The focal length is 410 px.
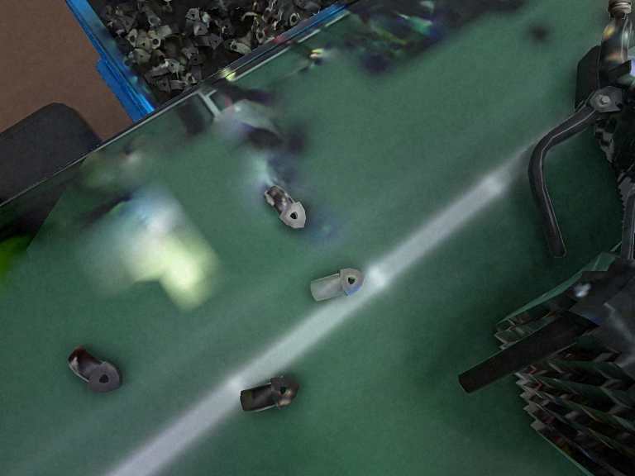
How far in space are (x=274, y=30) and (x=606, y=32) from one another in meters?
0.383

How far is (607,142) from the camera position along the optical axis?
0.318 m

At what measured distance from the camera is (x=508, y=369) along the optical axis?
0.650ft

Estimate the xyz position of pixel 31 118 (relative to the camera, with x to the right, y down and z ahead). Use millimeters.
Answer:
(-580, -242, 825)

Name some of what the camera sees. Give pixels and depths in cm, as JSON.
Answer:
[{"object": "loose dark clip", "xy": [264, 392], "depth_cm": 24.8}, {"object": "blue plastic crate", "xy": [141, 88], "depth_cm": 48.2}]

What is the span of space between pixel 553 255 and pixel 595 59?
163 millimetres

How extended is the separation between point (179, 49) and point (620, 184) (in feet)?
1.685

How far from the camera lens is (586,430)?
19.1cm

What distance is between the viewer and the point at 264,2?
1.737 feet

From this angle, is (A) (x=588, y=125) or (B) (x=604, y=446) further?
(A) (x=588, y=125)

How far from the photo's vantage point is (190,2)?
0.532 meters

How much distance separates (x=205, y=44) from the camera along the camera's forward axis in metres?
0.521

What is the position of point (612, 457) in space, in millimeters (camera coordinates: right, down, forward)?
(125, 93, 173)

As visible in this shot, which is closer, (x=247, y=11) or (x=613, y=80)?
(x=613, y=80)

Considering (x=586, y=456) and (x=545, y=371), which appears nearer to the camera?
(x=586, y=456)

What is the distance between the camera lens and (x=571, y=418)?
202 millimetres

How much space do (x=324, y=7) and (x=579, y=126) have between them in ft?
1.286

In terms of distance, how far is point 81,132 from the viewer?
828mm
